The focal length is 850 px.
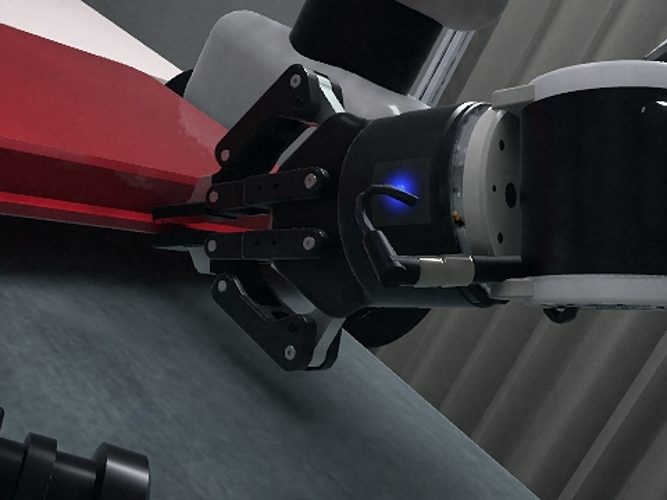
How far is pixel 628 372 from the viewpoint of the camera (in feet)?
5.197

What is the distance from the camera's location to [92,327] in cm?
34.5

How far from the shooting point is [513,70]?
1.846m

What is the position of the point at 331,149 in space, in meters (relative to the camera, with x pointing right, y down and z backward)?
(-0.001, -0.041, -0.344)

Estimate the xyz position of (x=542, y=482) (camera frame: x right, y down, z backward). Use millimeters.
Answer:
(401, 446, -1636)

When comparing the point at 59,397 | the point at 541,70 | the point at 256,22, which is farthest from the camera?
the point at 541,70

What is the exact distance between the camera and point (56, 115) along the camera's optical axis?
40.7 cm

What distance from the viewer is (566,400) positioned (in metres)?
1.620

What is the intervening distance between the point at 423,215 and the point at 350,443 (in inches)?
4.81

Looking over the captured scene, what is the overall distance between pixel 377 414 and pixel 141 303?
0.122 metres

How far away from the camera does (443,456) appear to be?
394 millimetres

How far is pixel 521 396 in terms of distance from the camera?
1686 mm

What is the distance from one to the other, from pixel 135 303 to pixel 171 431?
0.099m

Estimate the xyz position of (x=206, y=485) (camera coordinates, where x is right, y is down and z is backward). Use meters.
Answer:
(-0.042, 0.078, -0.281)

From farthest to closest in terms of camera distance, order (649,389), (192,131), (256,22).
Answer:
(649,389) → (256,22) → (192,131)

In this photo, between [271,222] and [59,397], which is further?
[271,222]

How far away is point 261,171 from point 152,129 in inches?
4.66

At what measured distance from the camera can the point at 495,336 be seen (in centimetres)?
172.3

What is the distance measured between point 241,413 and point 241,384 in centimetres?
2.5

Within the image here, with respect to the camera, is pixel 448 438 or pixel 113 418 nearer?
pixel 113 418

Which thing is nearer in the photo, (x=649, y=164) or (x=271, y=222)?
(x=649, y=164)

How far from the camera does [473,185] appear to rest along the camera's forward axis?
276 mm

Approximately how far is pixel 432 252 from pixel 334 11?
490 mm
